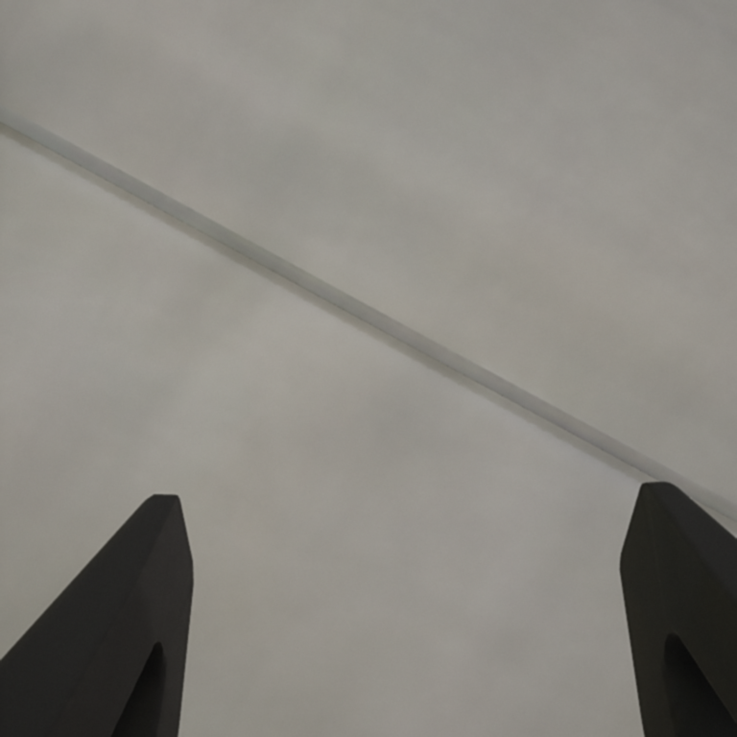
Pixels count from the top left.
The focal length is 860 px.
lens-to-surface at (698,643) distance (inches): 2.9
camera depth of the surface at (665,542) (inches): 3.2
point-to-point distance the surface at (698,643)–the surface at (86,660) (inches): 2.0
distance from camera to the surface at (72,722) (inches): 2.4
distance from camera to the surface at (164,626) (inches): 3.4
3D dist the surface at (141,596) to the surface at (700,627) (inches): 1.9
